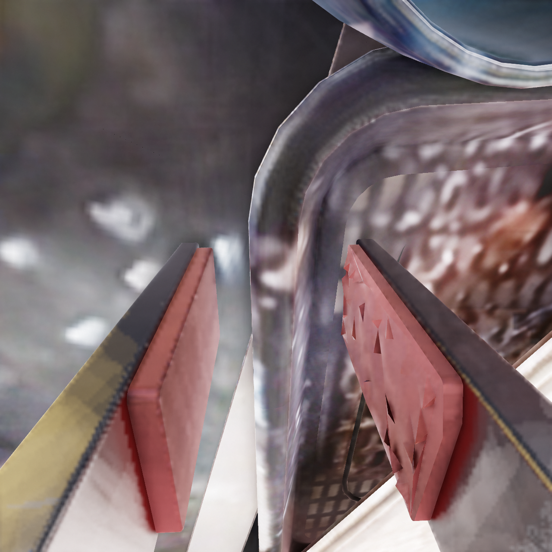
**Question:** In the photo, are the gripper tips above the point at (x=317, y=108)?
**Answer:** no

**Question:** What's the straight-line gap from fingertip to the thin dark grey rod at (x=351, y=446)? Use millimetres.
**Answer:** 95

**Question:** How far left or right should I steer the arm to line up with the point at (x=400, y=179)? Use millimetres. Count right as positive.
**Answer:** +28

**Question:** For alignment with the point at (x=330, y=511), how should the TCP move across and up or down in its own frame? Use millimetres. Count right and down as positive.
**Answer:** (+27, +139)

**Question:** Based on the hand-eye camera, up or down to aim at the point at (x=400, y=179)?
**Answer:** up

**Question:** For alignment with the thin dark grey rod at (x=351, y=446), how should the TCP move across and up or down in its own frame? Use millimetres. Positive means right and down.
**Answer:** (+30, +84)

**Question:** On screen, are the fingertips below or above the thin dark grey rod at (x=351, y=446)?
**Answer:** above

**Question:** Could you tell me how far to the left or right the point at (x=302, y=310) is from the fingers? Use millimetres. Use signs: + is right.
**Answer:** +6

